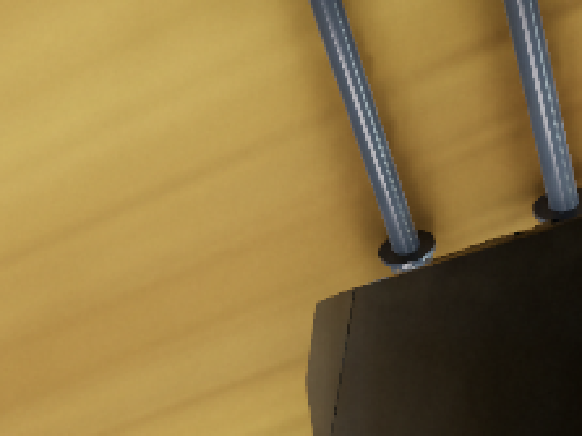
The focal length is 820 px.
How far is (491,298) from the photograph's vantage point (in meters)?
0.040

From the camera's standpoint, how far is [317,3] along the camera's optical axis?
127 mm

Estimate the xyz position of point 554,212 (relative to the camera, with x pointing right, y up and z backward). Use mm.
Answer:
(46, 1, -150)

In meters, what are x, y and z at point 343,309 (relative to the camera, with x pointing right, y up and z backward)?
(0.004, -0.008, -0.068)

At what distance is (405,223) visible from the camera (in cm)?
14.8

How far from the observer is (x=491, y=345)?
0.040 m

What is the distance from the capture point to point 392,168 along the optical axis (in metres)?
0.143

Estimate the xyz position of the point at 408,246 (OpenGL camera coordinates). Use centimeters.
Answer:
(2.1, -0.5, -15.0)

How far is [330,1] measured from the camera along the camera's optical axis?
12.7 cm

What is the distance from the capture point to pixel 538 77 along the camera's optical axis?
13.6 centimetres

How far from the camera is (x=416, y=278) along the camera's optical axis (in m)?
0.050

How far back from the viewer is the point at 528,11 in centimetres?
13.1
